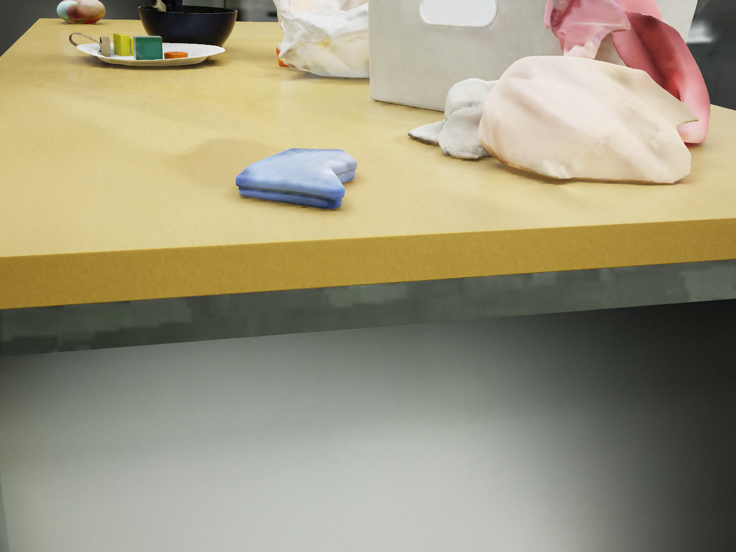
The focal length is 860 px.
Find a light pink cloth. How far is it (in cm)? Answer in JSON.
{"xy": [598, 118], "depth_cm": 69.8}
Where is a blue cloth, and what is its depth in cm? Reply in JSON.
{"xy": [319, 168], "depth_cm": 62.4}
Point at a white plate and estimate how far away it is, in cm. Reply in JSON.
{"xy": [197, 50], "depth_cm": 140.5}
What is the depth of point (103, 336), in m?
0.53
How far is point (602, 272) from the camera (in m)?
0.61
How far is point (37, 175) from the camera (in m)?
0.65
